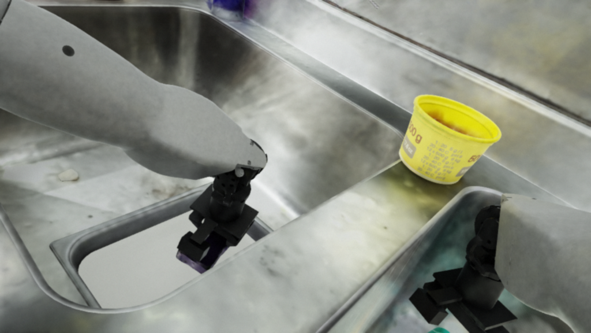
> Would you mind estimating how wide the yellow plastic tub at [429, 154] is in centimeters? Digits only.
10.3
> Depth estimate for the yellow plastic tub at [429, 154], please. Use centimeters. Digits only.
49.1
